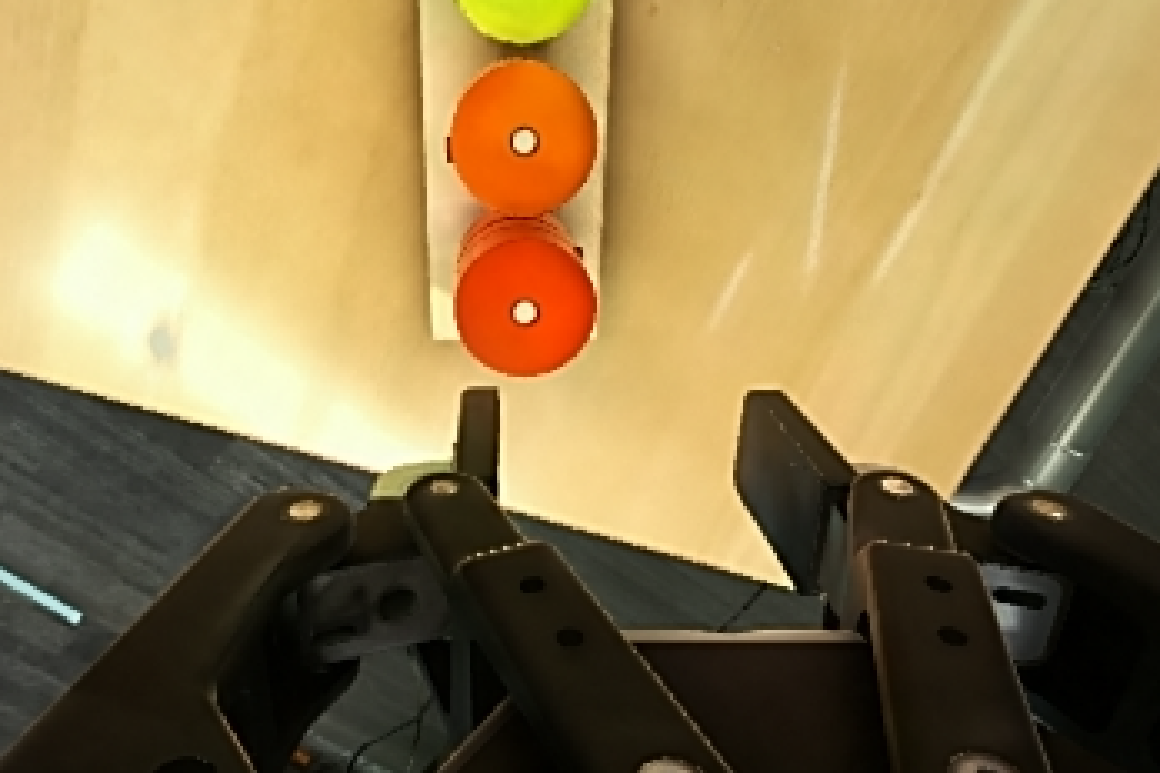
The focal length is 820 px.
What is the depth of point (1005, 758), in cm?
6.6
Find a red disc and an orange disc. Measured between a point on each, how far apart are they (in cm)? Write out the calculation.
Red disc: pixel (568, 314), depth: about 21.2 cm
Orange disc: pixel (558, 98), depth: about 20.0 cm
Gap in the image plane: about 5.1 cm
Depth gap = 21.2 - 20.0 = 1.2 cm
Distance = sqrt(gap in the image plane^2 + depth gap^2) = sqrt(5.1^2 + 1.2^2) = 5.2 cm
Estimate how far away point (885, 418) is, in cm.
30.1
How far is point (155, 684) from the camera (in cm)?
7.6
